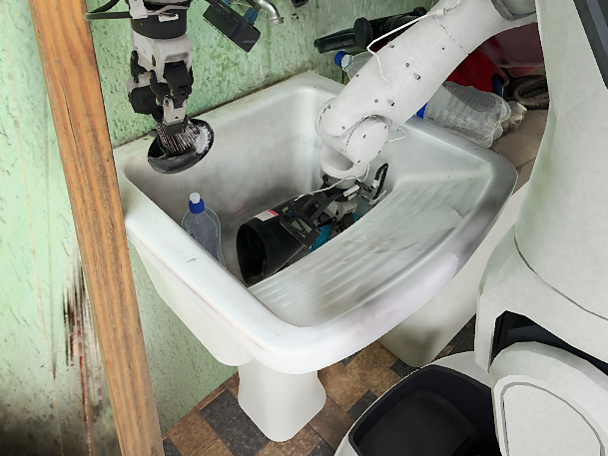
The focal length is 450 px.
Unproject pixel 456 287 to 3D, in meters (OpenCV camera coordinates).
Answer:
(0.346, 0.135, 1.018)

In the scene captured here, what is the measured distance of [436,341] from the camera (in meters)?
1.199

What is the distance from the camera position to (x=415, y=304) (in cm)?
49.1

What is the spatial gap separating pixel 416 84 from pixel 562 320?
0.375 m

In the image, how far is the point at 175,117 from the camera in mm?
511

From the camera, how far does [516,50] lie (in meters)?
0.733

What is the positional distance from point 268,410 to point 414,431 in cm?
36.9

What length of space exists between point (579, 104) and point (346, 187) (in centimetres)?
46.8

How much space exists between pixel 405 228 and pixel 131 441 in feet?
1.601

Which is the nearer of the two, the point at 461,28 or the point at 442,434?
the point at 461,28

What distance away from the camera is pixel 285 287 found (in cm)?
57.0

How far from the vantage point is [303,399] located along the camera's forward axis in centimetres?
116.1

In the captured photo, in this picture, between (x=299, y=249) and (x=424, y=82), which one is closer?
(x=424, y=82)

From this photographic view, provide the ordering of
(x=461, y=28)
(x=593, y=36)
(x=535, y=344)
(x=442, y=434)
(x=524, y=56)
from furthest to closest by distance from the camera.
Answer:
(x=442, y=434), (x=524, y=56), (x=461, y=28), (x=535, y=344), (x=593, y=36)

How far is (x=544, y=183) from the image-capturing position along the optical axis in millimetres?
357

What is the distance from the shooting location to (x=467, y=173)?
0.686 m

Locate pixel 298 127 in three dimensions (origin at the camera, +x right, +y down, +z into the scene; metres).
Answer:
(-0.012, -0.203, 0.892)

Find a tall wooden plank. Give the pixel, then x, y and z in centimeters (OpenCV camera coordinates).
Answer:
(115,290), at (-24.4, 8.1, 57.4)
